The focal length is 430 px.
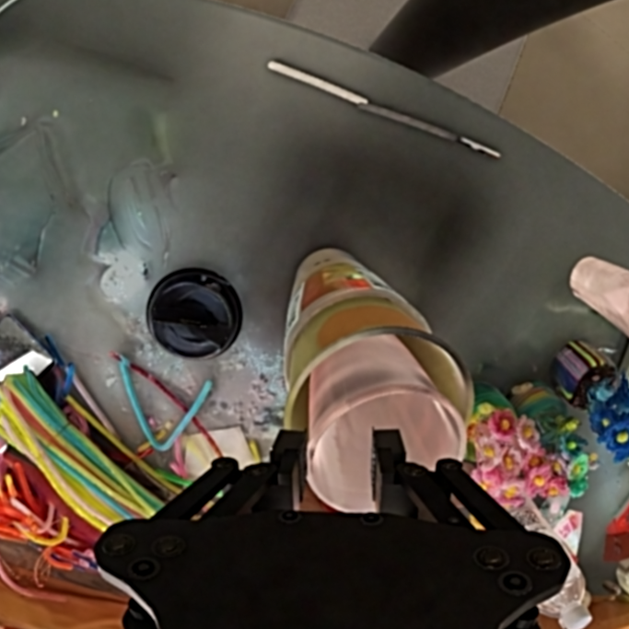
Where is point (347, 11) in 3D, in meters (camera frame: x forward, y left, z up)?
(0.700, -0.051, 0.589)

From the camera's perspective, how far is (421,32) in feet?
1.52

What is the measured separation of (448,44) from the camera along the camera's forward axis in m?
0.45

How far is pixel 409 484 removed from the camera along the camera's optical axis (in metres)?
0.10

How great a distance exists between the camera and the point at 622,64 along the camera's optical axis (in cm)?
99.9

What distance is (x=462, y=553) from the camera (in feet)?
0.22

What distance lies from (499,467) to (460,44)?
47.2 cm

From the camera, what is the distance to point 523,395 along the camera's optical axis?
1.381 feet

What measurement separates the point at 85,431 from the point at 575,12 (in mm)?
614

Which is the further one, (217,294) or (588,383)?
(588,383)

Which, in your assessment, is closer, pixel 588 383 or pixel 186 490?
pixel 186 490

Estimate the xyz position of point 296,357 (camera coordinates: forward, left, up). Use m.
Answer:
(0.204, 0.009, -0.020)

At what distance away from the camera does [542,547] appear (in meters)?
0.07

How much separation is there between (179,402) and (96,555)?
356 millimetres

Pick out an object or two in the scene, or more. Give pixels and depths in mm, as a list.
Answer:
- drink cup [319, 284]: 256 mm

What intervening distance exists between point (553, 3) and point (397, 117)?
0.18 metres

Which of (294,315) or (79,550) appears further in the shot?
(79,550)

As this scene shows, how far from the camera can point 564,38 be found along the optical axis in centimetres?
96.9
